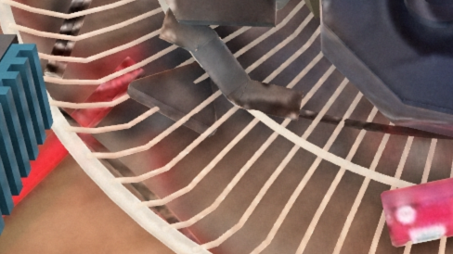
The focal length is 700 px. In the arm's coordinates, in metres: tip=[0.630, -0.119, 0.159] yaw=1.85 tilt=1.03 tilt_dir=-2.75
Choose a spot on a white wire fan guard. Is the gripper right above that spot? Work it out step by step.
White wire fan guard: at (96, 169)
Spot straight below the gripper: (359, 191)
Gap right in the image ≈ -0.063 m
Gap up in the image ≈ 0.002 m
Image right, in the arm's axes = (cos(yaw), sin(yaw)) = (cos(1.85), sin(1.85)) = (-0.276, 0.961)
Image up, in the arm's axes = (-sin(yaw), cos(yaw)) = (-0.961, -0.276)
Move = gap right · image right + gap up · image up = -0.063 · (-0.276, 0.961) + 0.002 · (-0.961, -0.276) = (0.015, -0.061) m
New position = tip + move = (0.630, -0.119) + (0.015, -0.061) = (0.645, -0.180) m
Length of the move = √(0.015² + (-0.061)²) = 0.063 m
Lined up (within 0.02 m)? 0.063 ≥ 0.02, so no
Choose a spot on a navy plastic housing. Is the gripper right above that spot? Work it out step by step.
Navy plastic housing: at (450, 48)
Spot straight below the gripper: (359, 191)
Gap right in the image ≈ 0.025 m
Gap up in the image ≈ 0.024 m
Image right, in the arm's axes = (cos(yaw), sin(yaw)) = (cos(1.85), sin(1.85)) = (-0.276, 0.961)
Image up, in the arm's axes = (-sin(yaw), cos(yaw)) = (-0.961, -0.276)
Move = gap right · image right + gap up · image up = 0.025 · (-0.276, 0.961) + 0.024 · (-0.961, -0.276) = (-0.030, 0.017) m
New position = tip + move = (0.630, -0.119) + (-0.030, 0.017) = (0.600, -0.102) m
Length of the move = √((-0.030)² + 0.017²) = 0.034 m
Lined up (within 0.02 m)? 0.034 ≥ 0.02, so no
